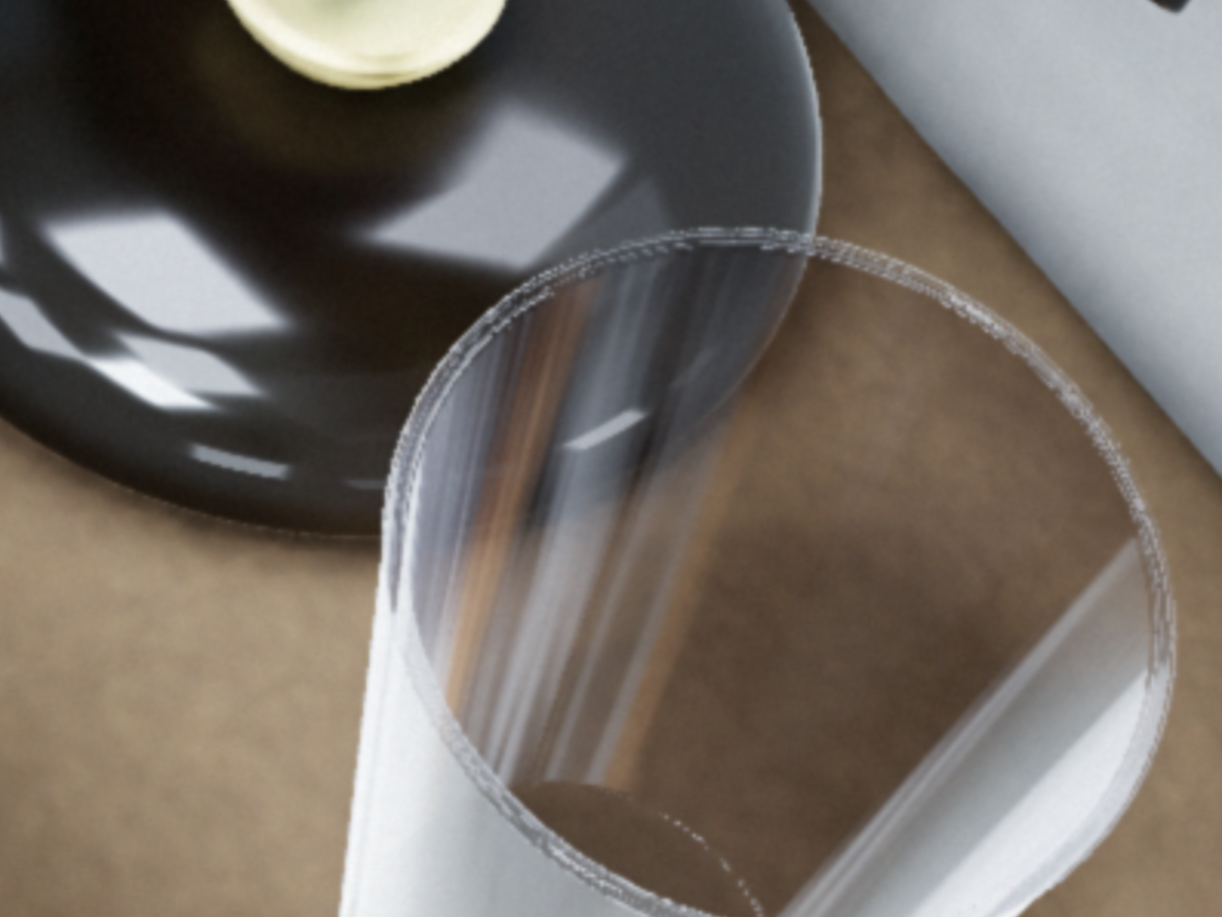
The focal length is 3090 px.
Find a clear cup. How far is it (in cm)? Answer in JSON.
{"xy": [644, 500], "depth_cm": 20.6}
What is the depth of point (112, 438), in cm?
24.1
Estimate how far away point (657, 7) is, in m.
0.269
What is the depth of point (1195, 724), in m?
0.253
